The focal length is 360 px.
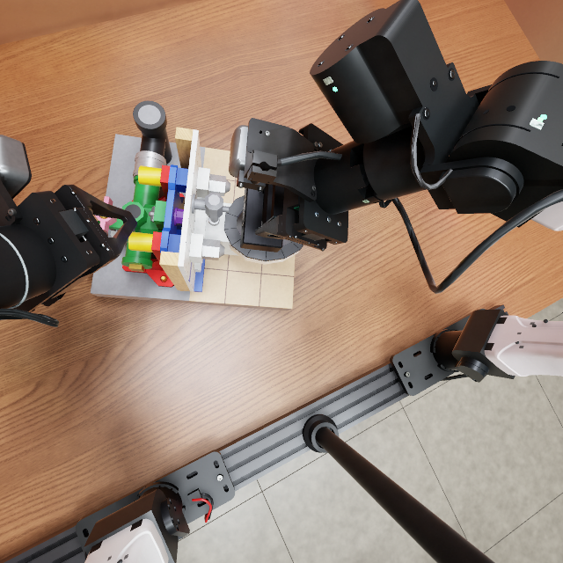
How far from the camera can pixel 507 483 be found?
1.385 m

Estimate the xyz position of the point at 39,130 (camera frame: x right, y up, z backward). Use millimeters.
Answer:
(-390, 243, -571)

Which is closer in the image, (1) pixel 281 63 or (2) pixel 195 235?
(2) pixel 195 235

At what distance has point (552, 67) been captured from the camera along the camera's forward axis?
7.99 inches

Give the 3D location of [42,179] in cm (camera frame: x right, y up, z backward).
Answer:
(-37.6, 16.1, -55.9)

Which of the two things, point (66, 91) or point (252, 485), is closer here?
point (66, 91)

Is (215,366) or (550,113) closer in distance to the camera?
(550,113)

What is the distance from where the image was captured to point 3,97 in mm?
570

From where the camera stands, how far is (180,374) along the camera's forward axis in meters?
0.546

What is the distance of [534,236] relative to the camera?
713mm

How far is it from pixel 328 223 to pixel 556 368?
0.967 feet

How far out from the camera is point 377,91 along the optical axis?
225 mm

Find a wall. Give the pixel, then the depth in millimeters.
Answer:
(179,277), 428 millimeters

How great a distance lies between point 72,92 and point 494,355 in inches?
29.41

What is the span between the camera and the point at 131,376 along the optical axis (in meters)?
0.533

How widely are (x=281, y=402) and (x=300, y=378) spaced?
4.8 centimetres

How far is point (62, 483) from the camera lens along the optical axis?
1.618ft

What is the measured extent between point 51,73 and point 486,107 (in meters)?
0.676
